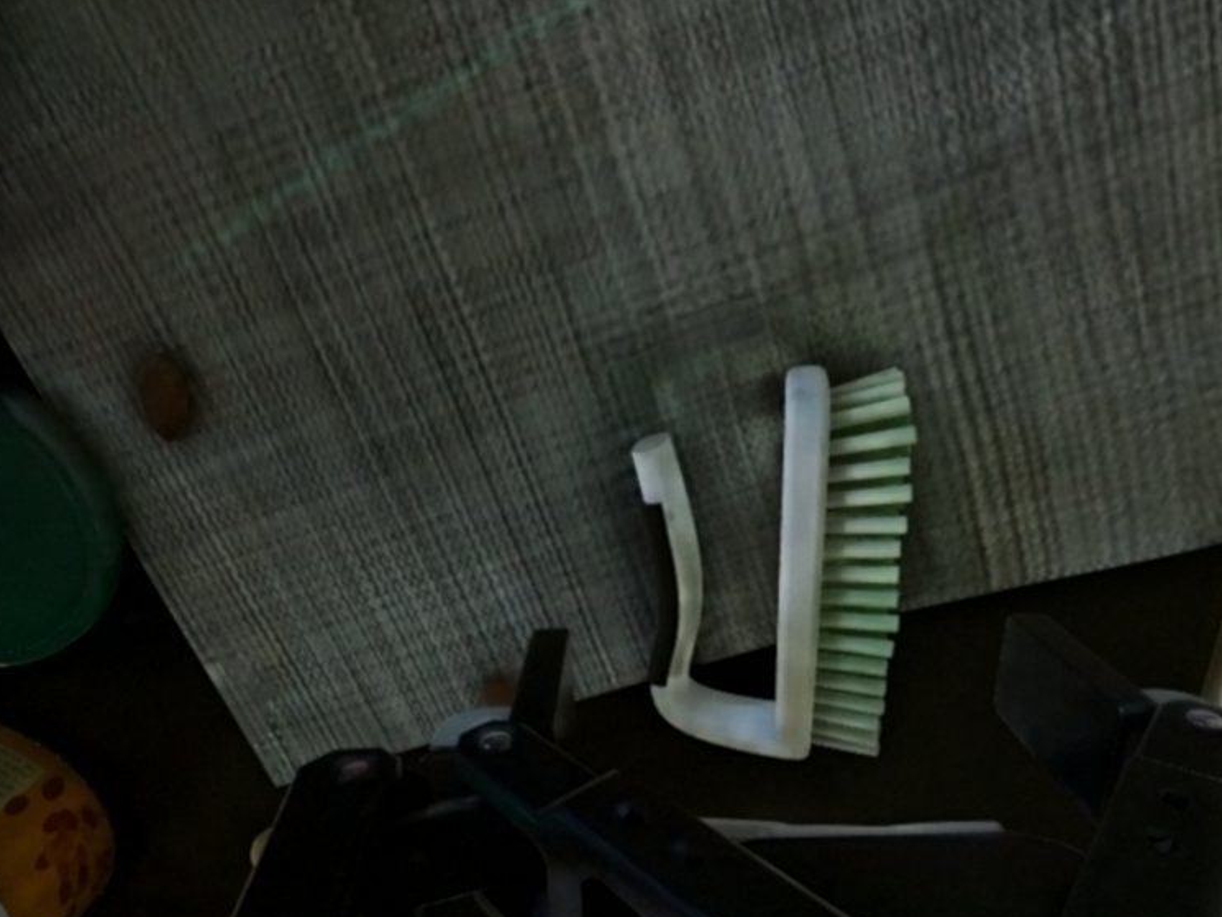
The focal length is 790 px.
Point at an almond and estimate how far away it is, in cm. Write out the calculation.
Position in the image: (164, 401)
Edges: (150, 360), (176, 439)
Size in pixels = √((176 - 150)² + (439 - 360)²) = 83 px
Actual size ≈ 2.0 cm
Depth = focal length × actual size / size in pixels = 790 × 2.0 / 83 = 19.0 cm
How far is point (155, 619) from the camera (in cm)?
23.4
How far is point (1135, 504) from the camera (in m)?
0.203
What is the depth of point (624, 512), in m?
0.216
